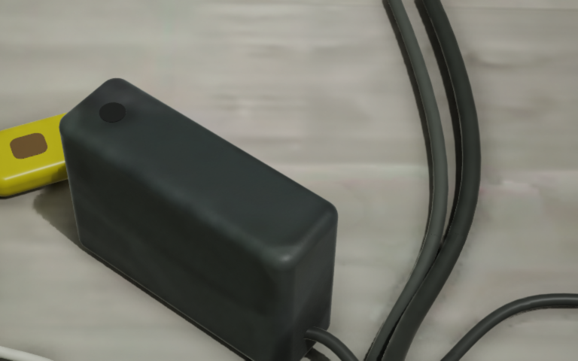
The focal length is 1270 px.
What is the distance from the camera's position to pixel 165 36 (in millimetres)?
486

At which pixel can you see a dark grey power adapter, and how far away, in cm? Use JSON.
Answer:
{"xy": [240, 288], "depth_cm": 36.6}

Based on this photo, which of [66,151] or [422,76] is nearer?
[66,151]

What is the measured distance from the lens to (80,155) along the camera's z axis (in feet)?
1.237

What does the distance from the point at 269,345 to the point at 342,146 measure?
100mm

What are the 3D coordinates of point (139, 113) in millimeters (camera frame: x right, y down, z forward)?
(-44, -20, 378)

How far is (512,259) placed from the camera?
42.1cm

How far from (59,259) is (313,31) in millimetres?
139

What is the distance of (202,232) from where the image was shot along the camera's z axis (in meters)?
0.359

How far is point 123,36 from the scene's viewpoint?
486mm

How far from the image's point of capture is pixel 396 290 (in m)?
0.412

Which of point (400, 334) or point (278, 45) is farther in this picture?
point (278, 45)

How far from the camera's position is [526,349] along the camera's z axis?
39.9cm

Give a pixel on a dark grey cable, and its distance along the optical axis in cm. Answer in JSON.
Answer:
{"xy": [546, 298], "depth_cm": 40.5}

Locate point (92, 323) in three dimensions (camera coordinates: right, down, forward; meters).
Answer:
(-0.062, 0.045, 0.402)

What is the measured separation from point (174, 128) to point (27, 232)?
81 mm

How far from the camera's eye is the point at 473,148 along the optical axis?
44.0 cm

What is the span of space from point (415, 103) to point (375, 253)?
71 mm

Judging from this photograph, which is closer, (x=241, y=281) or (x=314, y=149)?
(x=241, y=281)
